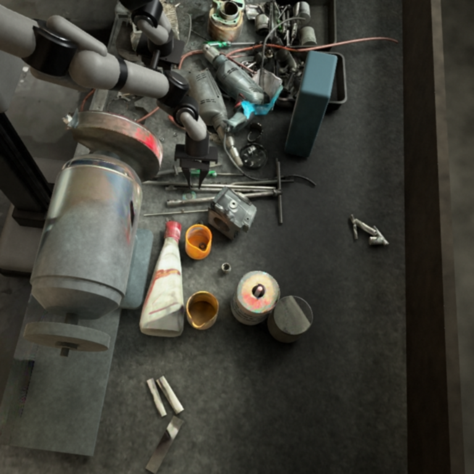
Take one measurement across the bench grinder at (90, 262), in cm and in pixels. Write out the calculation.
Actual size ≈ 68.6 cm
Opposite edges: (50, 451), (122, 116)
Size in the image = √((122 − 50)² + (451 − 116)²) = 343 px
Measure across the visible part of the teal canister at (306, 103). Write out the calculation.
Actual size ≈ 27.2 cm
Opposite edges: (296, 155), (317, 51)
Size in the image = √((317 − 296)² + (155 − 51)²) = 106 px
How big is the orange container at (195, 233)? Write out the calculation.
Actual size ≈ 8.6 cm
Opposite edges: (197, 259), (199, 224)
Size in the image = √((199 − 197)² + (259 − 224)²) = 35 px
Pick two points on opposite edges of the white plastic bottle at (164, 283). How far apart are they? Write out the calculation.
Actual size ≈ 23.1 cm
Opposite edges: (160, 336), (168, 237)
Size in the image = √((168 − 160)² + (336 − 237)²) = 99 px
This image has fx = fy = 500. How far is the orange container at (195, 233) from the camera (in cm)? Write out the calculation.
Depth = focal length × actual size / size in the image = 500 × 8.6 / 35 = 122.9 cm
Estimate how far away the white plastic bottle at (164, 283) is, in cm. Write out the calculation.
Depth = focal length × actual size / size in the image = 500 × 23.1 / 99 = 116.7 cm
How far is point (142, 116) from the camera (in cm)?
138.8
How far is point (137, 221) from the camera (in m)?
1.02
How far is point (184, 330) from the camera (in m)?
1.14
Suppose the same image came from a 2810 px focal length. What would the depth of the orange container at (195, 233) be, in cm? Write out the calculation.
Depth = focal length × actual size / size in the image = 2810 × 8.6 / 35 = 690.5 cm
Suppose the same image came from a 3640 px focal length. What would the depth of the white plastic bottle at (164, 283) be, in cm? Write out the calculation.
Depth = focal length × actual size / size in the image = 3640 × 23.1 / 99 = 849.3 cm
